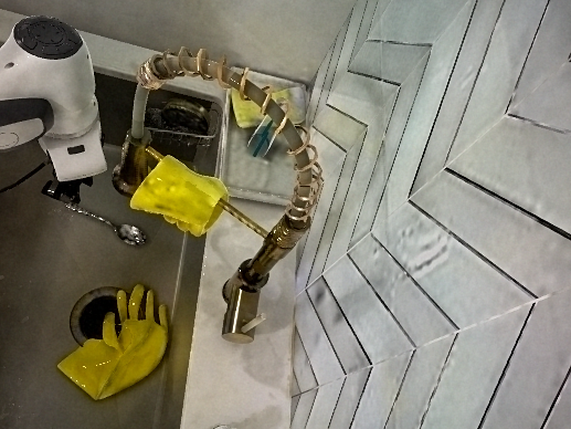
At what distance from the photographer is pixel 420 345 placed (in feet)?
1.525

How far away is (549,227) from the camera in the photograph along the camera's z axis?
345 mm

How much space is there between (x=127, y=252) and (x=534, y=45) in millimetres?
815

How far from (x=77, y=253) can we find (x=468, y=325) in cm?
78.4

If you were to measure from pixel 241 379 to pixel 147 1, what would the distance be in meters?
0.597

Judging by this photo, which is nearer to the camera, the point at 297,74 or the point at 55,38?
the point at 55,38

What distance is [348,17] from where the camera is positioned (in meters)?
0.849

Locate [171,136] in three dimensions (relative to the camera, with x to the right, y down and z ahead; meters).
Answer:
(-0.204, -0.140, 0.960)

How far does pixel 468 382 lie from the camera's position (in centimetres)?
39.3

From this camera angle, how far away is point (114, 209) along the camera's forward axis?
3.425 ft

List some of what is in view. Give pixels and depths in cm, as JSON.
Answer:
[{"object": "round scrubber", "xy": [183, 110], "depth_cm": 91.2}, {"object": "yellow rubber glove", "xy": [193, 205], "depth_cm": 62.3}, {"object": "silver spoon", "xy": [135, 234], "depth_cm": 103.4}, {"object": "faucet", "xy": [274, 249], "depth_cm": 61.1}]

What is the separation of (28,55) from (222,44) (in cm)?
40.0

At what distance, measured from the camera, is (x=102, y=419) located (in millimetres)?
886

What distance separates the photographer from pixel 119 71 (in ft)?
2.956

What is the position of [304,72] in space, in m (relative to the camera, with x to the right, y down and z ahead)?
(0.034, -0.258, 0.969)

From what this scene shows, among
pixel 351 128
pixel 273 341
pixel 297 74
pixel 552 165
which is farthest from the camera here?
pixel 297 74

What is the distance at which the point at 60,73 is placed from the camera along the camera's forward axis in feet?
1.969

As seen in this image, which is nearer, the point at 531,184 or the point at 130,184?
the point at 531,184
